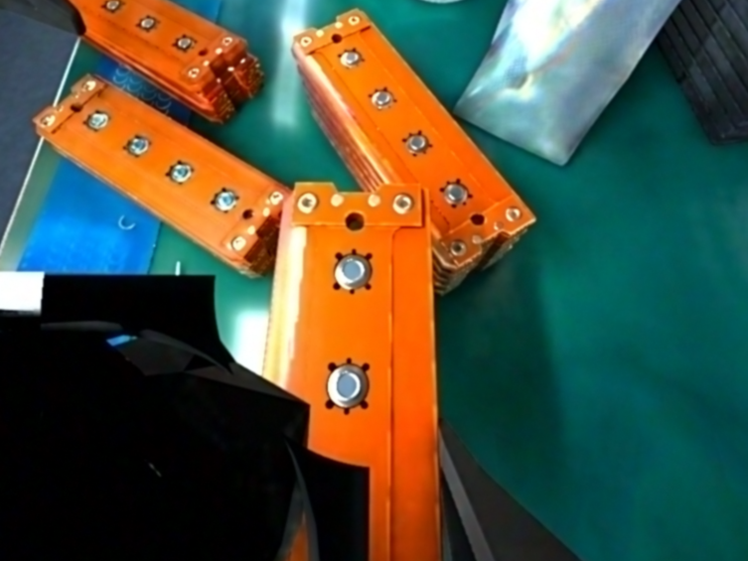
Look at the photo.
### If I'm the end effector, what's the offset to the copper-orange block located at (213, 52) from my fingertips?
left 121 millimetres, then up 155 millimetres, then forward 215 millimetres

